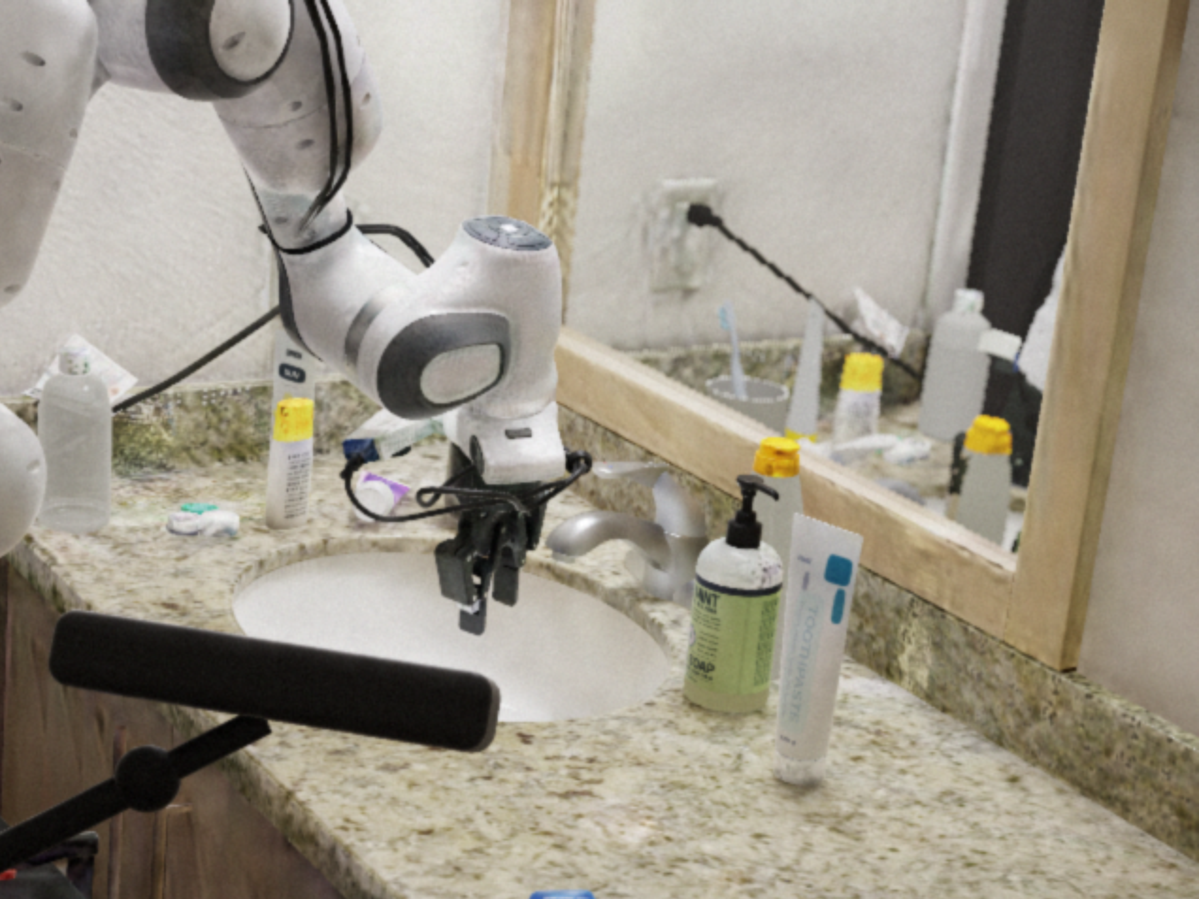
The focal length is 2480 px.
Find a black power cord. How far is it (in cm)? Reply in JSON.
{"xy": [185, 372], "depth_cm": 228.5}
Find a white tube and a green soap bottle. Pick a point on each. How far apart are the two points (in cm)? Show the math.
White tube: pixel (802, 685), depth: about 178.4 cm
Green soap bottle: pixel (732, 624), depth: about 189.8 cm
Gap in the image plane: about 5.5 cm
Depth gap = 189.8 - 178.4 = 11.4 cm
Total distance = sqrt(gap in the image plane^2 + depth gap^2) = sqrt(5.5^2 + 11.4^2) = 12.7 cm
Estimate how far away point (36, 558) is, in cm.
215.1
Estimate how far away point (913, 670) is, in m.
1.985
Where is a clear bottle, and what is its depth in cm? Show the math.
Pixel: (66, 415)
Opposite edges: (74, 375), (74, 533)
Size in pixels = 533 - 375 = 158 px
True size: about 14.1 cm
Depth = focal length * true size / size in pixels = 2480 * 14.1 / 158 = 221.3 cm
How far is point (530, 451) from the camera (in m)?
1.887
